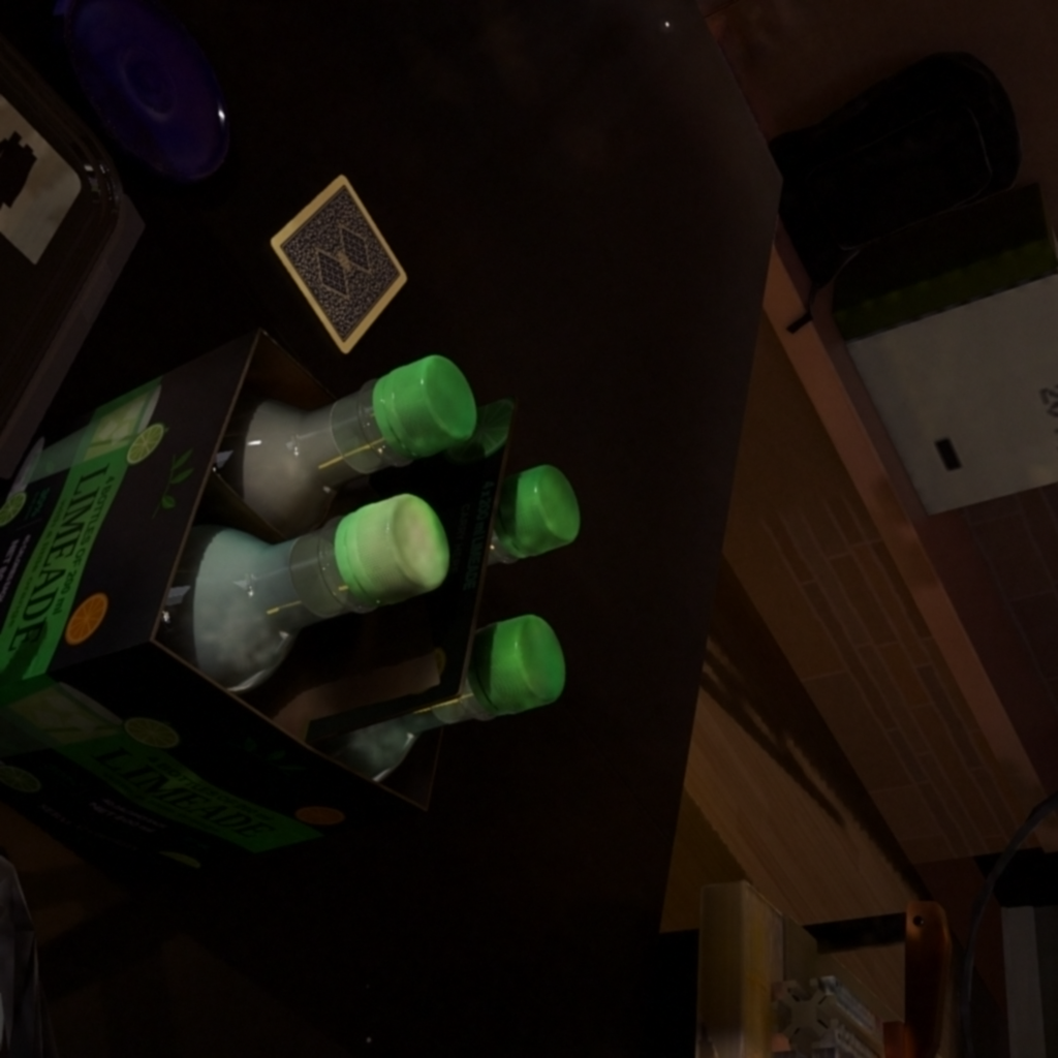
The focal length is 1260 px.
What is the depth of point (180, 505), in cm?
33.4
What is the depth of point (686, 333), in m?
1.011
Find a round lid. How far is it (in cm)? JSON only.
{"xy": [149, 103], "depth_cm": 52.5}
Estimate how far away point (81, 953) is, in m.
0.394
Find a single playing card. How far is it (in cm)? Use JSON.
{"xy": [352, 246], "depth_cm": 63.1}
